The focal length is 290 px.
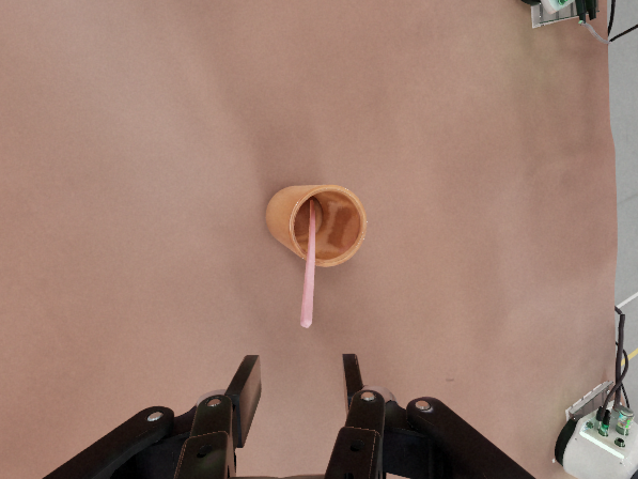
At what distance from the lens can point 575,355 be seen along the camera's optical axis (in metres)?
0.691

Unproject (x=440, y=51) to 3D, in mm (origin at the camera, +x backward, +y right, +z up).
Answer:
(-444, 186, 286)

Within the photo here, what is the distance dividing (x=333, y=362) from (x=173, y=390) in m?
0.228

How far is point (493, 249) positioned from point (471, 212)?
9.4 centimetres

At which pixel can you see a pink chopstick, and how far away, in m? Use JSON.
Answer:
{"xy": [311, 245], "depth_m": 0.288}

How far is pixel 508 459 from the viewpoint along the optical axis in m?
0.075

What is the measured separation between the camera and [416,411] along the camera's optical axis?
9.8cm

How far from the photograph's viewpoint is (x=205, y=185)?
364mm

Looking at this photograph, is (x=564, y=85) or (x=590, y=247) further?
(x=590, y=247)

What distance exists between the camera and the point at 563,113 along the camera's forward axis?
55.2 centimetres

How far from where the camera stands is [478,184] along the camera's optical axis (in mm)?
509

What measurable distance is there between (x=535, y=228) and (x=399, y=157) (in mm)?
349

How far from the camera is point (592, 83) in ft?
1.858

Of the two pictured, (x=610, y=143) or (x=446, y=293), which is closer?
(x=446, y=293)

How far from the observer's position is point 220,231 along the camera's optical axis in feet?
1.239

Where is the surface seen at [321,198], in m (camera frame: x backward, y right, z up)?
(-0.376, 0.003, 0.053)

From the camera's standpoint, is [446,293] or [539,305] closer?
[446,293]

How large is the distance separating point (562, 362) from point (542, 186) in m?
0.431
